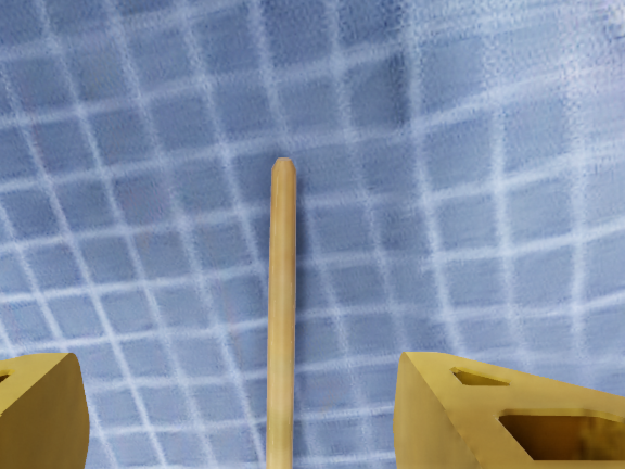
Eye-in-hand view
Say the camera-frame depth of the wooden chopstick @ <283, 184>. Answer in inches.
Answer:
I'd estimate 4.7 inches.
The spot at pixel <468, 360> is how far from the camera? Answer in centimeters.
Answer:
It's about 7.0 centimeters away.
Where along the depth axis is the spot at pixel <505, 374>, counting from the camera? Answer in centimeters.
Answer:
Looks like 6.6 centimeters.
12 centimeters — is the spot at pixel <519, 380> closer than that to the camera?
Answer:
yep
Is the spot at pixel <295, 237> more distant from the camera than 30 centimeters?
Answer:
nope
